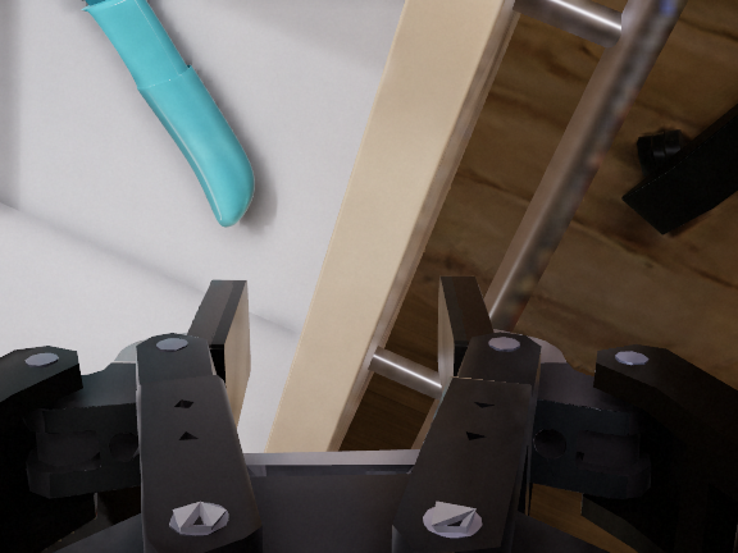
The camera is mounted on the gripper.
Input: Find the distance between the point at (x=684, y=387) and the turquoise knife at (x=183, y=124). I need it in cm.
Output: roughly 22 cm
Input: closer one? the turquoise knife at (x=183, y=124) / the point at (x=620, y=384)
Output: I'd say the point at (x=620, y=384).
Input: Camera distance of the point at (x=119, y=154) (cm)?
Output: I'd say 34 cm.
